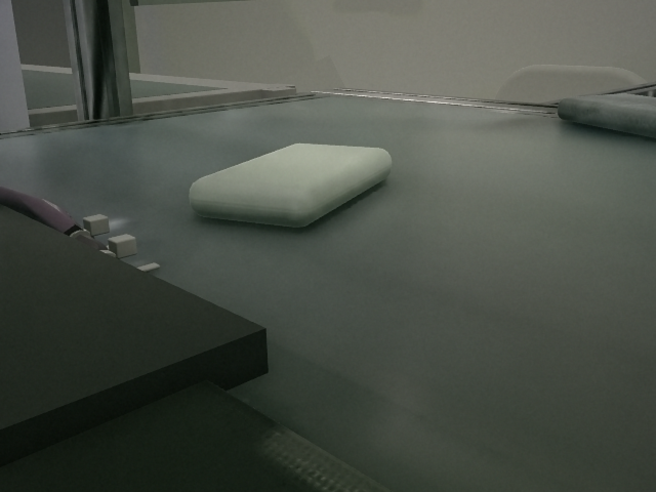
What's the depth to the rounded rectangular case located at x=268, y=187? Tell me briefly. About 23 centimeters from the camera.
How long would a straight line from pixel x=238, y=451 to the grey rounded bar located at x=613, y=106 be? Tell me briefly. Somewhere around 36 centimeters.
Can you tell me which is farther away, pixel x=495, y=180 or the grey rounded bar located at x=613, y=106? Tell me briefly. The grey rounded bar located at x=613, y=106 is the farther one.
